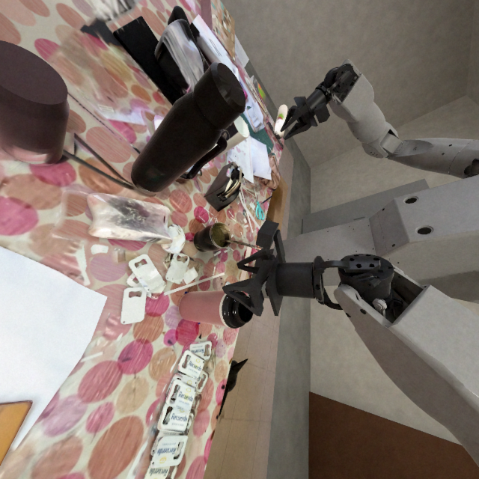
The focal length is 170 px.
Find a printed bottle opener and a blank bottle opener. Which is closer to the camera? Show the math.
Printed bottle opener: pixel (161, 456), depth ≈ 35.2 cm
Blank bottle opener: pixel (145, 276), depth ≈ 40.9 cm
Compare the depths: 35.2 < 40.9
Closer to the camera: printed bottle opener
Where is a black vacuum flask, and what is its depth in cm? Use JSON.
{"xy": [179, 148], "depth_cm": 31.8}
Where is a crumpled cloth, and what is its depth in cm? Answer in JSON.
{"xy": [179, 49], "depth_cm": 58.3}
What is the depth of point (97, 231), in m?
0.36
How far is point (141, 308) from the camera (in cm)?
39.2
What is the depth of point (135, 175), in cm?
41.4
